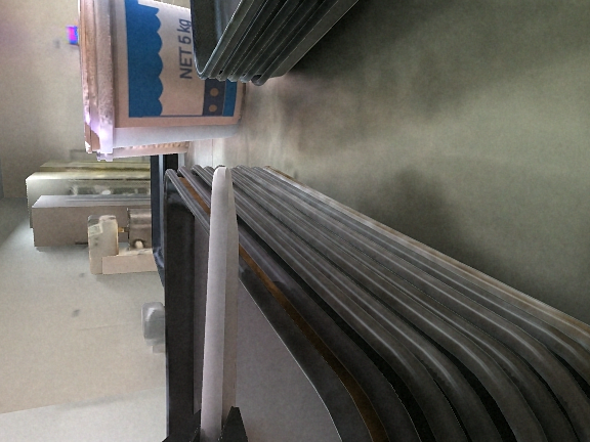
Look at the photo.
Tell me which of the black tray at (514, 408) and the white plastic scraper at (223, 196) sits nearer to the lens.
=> The white plastic scraper.
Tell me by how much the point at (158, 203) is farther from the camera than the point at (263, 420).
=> About 128.4 centimetres.
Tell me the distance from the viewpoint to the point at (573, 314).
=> About 17.6 centimetres.
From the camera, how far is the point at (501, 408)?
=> About 11.6 centimetres.
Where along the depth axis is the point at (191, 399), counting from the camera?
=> About 49.5 centimetres.
